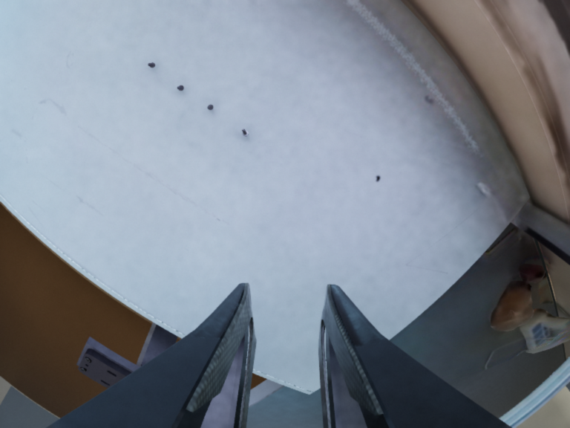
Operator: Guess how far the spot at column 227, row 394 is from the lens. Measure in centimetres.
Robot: 7.3 centimetres
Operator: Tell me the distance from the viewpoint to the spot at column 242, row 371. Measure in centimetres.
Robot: 8.0 centimetres
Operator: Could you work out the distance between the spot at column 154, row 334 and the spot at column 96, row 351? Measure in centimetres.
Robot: 11.8 centimetres
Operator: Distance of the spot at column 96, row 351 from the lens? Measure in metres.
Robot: 0.284 metres
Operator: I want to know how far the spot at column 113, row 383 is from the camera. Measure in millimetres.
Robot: 299 millimetres
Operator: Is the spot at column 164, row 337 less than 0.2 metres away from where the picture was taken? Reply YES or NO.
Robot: NO
